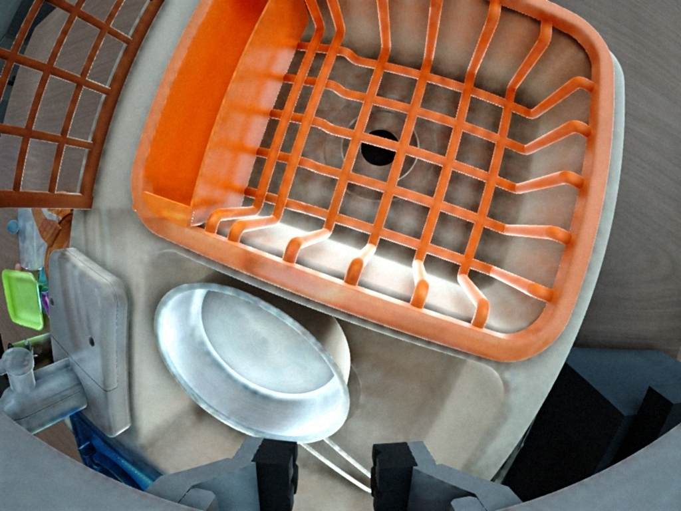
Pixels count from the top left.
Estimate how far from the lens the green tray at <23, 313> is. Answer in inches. roughly 11.0 inches
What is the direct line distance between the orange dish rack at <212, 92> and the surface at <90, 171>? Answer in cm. roughly 7.0 centimetres
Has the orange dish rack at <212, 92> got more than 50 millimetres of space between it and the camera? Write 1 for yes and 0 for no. 1
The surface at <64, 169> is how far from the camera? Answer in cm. roughly 25.9 centimetres
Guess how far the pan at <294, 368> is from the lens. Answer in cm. roughly 14.9 centimetres
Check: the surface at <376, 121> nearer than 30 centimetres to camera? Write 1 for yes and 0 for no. 1
